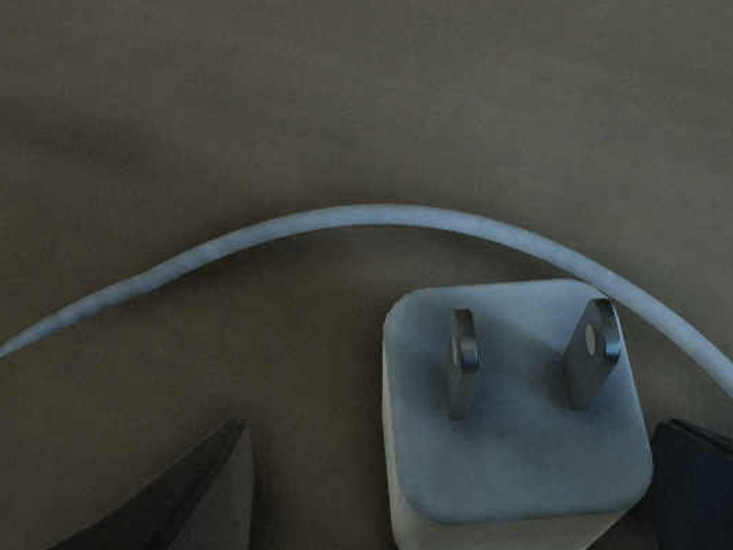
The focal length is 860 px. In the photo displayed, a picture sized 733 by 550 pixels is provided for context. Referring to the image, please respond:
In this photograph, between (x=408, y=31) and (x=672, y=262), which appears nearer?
(x=672, y=262)

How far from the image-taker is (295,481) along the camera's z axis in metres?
0.12

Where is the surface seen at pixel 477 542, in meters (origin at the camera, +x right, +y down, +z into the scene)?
(0.012, 0.029, 0.093)

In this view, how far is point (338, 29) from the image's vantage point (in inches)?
6.09

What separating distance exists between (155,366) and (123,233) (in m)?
0.02

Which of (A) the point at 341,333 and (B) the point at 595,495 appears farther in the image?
(A) the point at 341,333

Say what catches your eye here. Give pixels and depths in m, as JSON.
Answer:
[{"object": "small white wall plug", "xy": [480, 451], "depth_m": 0.088}]

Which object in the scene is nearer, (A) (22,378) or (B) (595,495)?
(B) (595,495)

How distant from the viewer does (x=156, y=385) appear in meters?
0.12

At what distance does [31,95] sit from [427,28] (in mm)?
71

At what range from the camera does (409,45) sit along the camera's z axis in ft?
0.50

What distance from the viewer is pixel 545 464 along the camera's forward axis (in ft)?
0.28

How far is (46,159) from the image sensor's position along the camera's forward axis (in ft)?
0.46

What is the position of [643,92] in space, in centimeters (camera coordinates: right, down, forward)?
(4.7, -3.1, 14.6)

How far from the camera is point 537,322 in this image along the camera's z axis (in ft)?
0.31

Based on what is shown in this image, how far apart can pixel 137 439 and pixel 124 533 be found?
5.6 centimetres

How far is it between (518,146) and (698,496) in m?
0.07

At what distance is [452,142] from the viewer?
14.2 centimetres
